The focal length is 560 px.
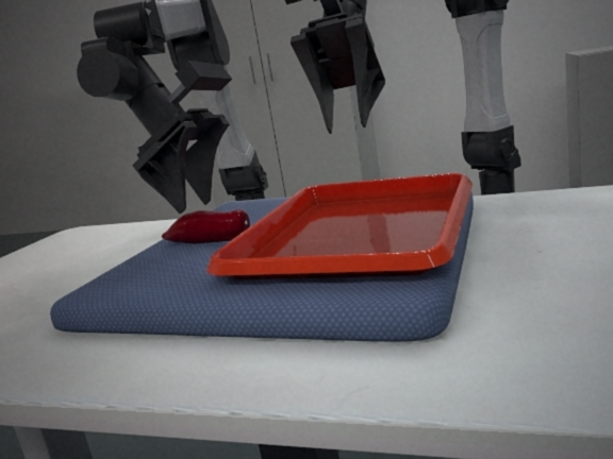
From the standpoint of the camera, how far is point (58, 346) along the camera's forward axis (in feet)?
1.972

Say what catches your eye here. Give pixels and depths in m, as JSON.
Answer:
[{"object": "red tray", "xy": [354, 238], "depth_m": 0.670}, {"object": "blue mat", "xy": [398, 307], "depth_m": 0.479}, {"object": "red pepper", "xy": [225, 227], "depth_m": 0.746}]

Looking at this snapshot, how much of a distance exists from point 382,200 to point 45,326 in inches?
18.91

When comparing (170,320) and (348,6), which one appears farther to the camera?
(348,6)

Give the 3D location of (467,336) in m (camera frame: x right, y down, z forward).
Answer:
(0.139, 0.092, 0.477)

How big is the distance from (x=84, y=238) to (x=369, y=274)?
2.359 ft

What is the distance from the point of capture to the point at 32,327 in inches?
26.28

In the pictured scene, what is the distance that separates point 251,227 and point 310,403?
0.309m

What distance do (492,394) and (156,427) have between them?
0.264 meters

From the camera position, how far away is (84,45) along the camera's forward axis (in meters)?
0.674

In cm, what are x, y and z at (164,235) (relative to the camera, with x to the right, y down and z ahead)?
(-19.9, 0.8, 78.3)

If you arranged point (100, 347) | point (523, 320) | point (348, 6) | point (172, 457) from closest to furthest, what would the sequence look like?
1. point (523, 320)
2. point (100, 347)
3. point (348, 6)
4. point (172, 457)

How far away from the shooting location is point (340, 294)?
0.520 metres

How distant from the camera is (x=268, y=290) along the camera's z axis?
560 millimetres

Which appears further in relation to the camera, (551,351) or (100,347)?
(100,347)

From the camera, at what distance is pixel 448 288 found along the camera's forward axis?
1.688ft

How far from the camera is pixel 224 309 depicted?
54.5 cm

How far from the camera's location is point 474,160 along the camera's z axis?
993 mm
